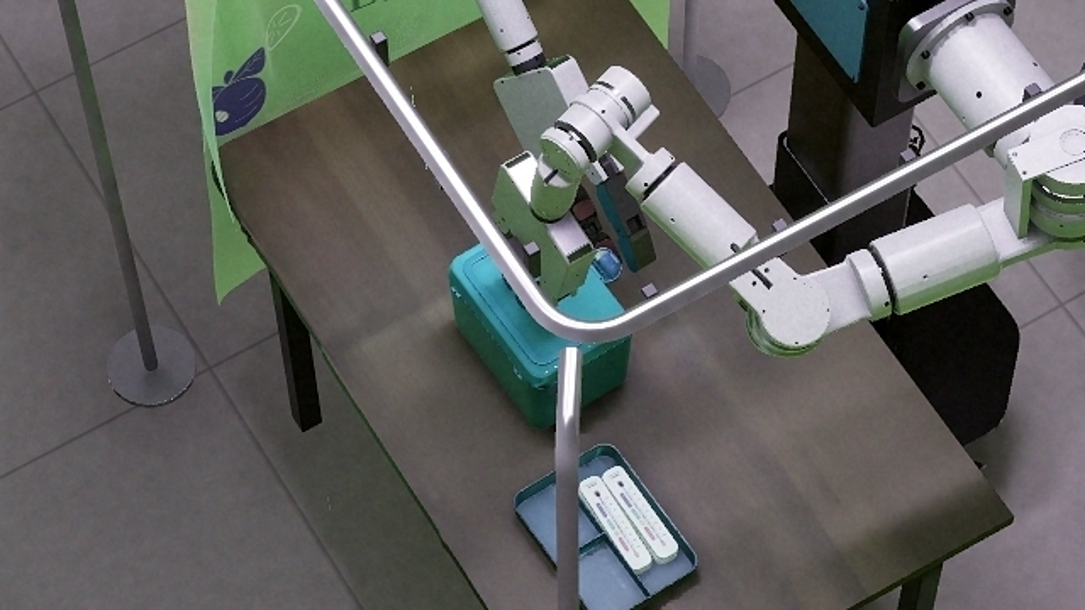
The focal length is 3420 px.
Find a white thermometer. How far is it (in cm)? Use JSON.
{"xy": [621, 537], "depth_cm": 436.0}
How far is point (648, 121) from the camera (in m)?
3.99
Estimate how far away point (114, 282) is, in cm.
542.4
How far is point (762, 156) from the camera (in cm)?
552.5
